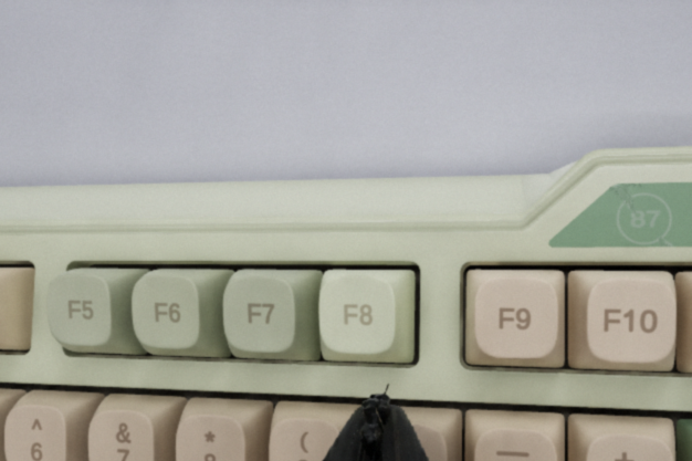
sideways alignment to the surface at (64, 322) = 65 mm to the left
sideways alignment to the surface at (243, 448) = 26 mm to the left
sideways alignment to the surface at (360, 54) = 8 mm to the left
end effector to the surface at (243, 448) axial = 18 mm
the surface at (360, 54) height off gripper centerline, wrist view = 31 mm up
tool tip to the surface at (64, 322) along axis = 35 mm
